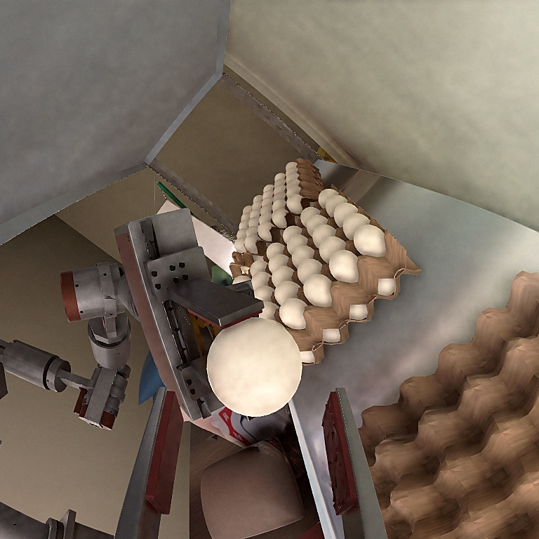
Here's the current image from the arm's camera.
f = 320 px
Distance the end effector must still advance to draw level with the egg at (x=269, y=363), in mm? -> 8 millimeters
Move the end effector until it points at the egg at (x=269, y=363) — how far in each direction, sideways and vertical, in mm? -> right 7 millimeters, then up 18 millimeters
To center the point at (x=80, y=6) on the gripper's axis, what sideways and vertical motion is required, in mm? -> left 128 millimeters, then up 191 millimeters
What offset, measured in the gripper's frame, separates the fingertips from the point at (x=23, y=137), in mm? -> left 213 millimeters, then up 93 millimeters, then forward 185 millimeters
Can you tell how far the egg trays at (x=330, y=337) is from the camera, in mm? -> 418 millimeters
How much space is there between your fingertips and the point at (x=208, y=337), in mm? -> 113 millimeters
How much more forward travel do the fingers need to be level with the point at (x=80, y=6), in mm? -> 162 millimeters
What is the lateral distance, with direction, from the gripper tips to the egg trays at (x=330, y=337), in mm? -> right 105 millimeters
